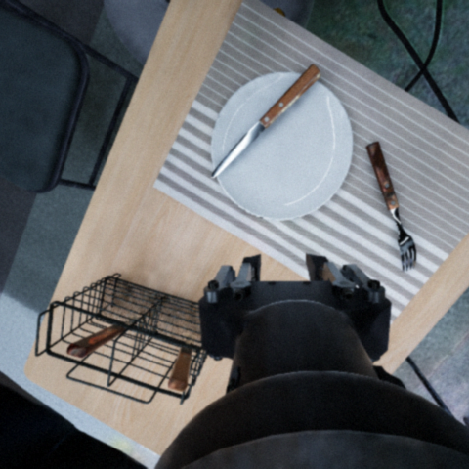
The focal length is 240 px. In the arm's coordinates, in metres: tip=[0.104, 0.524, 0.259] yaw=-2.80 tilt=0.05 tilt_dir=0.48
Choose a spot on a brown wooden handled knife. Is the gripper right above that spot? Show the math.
Brown wooden handled knife: pixel (289, 95)
Spot straight below the gripper: (282, 228)
Offset right in the image ≈ 0.009 m
Offset up in the image ≈ 0.185 m
Image right, in the arm's axes = (cos(yaw), sin(yaw)) = (cos(-2.80), sin(-2.80)) = (-0.942, -0.335)
Image up, in the arm's axes = (-sin(yaw), cos(yaw)) = (0.335, -0.942)
Move = offset right * image right + offset up * image up = 0.009 * (-0.942, -0.335) + 0.185 * (0.335, -0.942) = (0.053, -0.177) m
Goal = tip + move = (0.104, 0.524) + (0.053, -0.177) = (0.157, 0.347) m
Distance to move = sqrt(0.053^2 + (-0.177)^2) = 0.185 m
Lined up (within 0.02 m)? 0.185 >= 0.02, so no
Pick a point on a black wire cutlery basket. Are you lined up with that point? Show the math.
Black wire cutlery basket: pixel (183, 399)
Spot straight below the gripper: (282, 228)
Offset right in the image ≈ -0.123 m
Offset up in the image ≈ -0.189 m
Image right, in the arm's axes = (cos(yaw), sin(yaw)) = (cos(-2.80), sin(-2.80)) = (-0.942, -0.335)
Image up, in the arm's axes = (-sin(yaw), cos(yaw)) = (0.335, -0.942)
Move = offset right * image right + offset up * image up = -0.123 * (-0.942, -0.335) + (-0.189) * (0.335, -0.942) = (0.053, 0.219) m
Goal = tip + move = (0.104, 0.524) + (0.053, 0.219) = (0.157, 0.743) m
Distance to move = sqrt(0.053^2 + 0.219^2) = 0.225 m
Lined up (within 0.02 m)? 0.225 >= 0.02, so no
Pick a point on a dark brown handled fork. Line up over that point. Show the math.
Dark brown handled fork: pixel (378, 163)
Spot straight below the gripper: (282, 228)
Offset right in the image ≈ 0.134 m
Offset up in the image ≈ 0.093 m
Image right, in the arm's axes = (cos(yaw), sin(yaw)) = (cos(-2.80), sin(-2.80)) = (-0.942, -0.335)
Image up, in the arm's axes = (-sin(yaw), cos(yaw)) = (0.335, -0.942)
Move = offset right * image right + offset up * image up = 0.134 * (-0.942, -0.335) + 0.093 * (0.335, -0.942) = (-0.095, -0.132) m
Goal = tip + move = (0.104, 0.524) + (-0.095, -0.132) = (0.009, 0.392) m
Distance to move = sqrt((-0.095)^2 + (-0.132)^2) = 0.163 m
Already lined up (within 0.02 m)? 0.163 >= 0.02, so no
